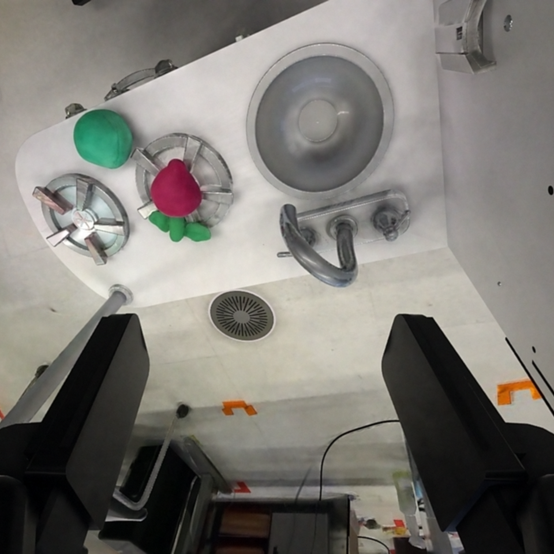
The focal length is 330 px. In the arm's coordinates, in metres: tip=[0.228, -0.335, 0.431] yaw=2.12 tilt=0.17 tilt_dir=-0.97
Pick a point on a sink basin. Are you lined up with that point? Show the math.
Sink basin: at (337, 90)
Going straight down, the gripper lands at: (310, 106)
Gap right in the image ≈ 0.032 m
Gap up in the image ≈ 0.020 m
Image right, in the arm's axes = (cos(yaw), sin(yaw)) = (cos(2.12), sin(2.12)) = (-0.522, 0.853)
Image up, in the arm's axes = (-sin(yaw), cos(yaw)) = (-0.853, -0.522)
Move = gap right × image right + gap up × image up = 0.032 × (-0.522, 0.853) + 0.020 × (-0.853, -0.522) = (-0.034, 0.017) m
Target = tip + move = (0.228, -0.335) + (-0.034, 0.017) = (0.194, -0.318) m
Distance to move = √((-0.034)² + 0.017²) = 0.038 m
Lined up (within 0.02 m)? 0.038 ≥ 0.02, so no
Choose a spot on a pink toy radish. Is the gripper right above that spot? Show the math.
Pink toy radish: at (175, 200)
Going straight down, the gripper lands at: (310, 106)
Gap right in the image ≈ -0.144 m
Gap up in the image ≈ -0.086 m
Image right, in the arm's axes = (cos(yaw), sin(yaw)) = (cos(2.12), sin(2.12)) = (-0.522, 0.853)
Image up, in the arm's axes = (-sin(yaw), cos(yaw)) = (-0.853, -0.522)
Move = gap right × image right + gap up × image up = -0.144 × (-0.522, 0.853) + (-0.086) × (-0.853, -0.522) = (0.149, -0.078) m
Target = tip + move = (0.228, -0.335) + (0.149, -0.078) = (0.377, -0.413) m
Distance to move = √(0.149² + (-0.078)²) = 0.168 m
Lined up (within 0.02 m)? 0.168 ≥ 0.02, so no
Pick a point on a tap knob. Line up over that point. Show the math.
Tap knob: at (383, 219)
Going straight down, the gripper lands at: (310, 106)
Gap right in the image ≈ 0.099 m
Gap up in the image ≈ -0.101 m
Image right, in the arm's axes = (cos(yaw), sin(yaw)) = (cos(2.12), sin(2.12)) = (-0.522, 0.853)
Image up, in the arm's axes = (-sin(yaw), cos(yaw)) = (-0.853, -0.522)
Move = gap right × image right + gap up × image up = 0.099 × (-0.522, 0.853) + (-0.101) × (-0.853, -0.522) = (0.034, 0.137) m
Target = tip + move = (0.228, -0.335) + (0.034, 0.137) = (0.262, -0.198) m
Distance to move = √(0.034² + 0.137²) = 0.141 m
Lined up already (within 0.02 m)? 0.141 ≥ 0.02, so no
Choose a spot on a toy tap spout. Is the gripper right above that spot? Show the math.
Toy tap spout: at (347, 261)
Going straight down, the gripper lands at: (310, 106)
Gap right in the image ≈ 0.056 m
Gap up in the image ≈ -0.119 m
Image right, in the arm's axes = (cos(yaw), sin(yaw)) = (cos(2.12), sin(2.12)) = (-0.522, 0.853)
Image up, in the arm's axes = (-sin(yaw), cos(yaw)) = (-0.853, -0.522)
Move = gap right × image right + gap up × image up = 0.056 × (-0.522, 0.853) + (-0.119) × (-0.853, -0.522) = (0.072, 0.110) m
Target = tip + move = (0.228, -0.335) + (0.072, 0.110) = (0.300, -0.225) m
Distance to move = √(0.072² + 0.110²) = 0.131 m
Lined up (within 0.02 m)? 0.131 ≥ 0.02, so no
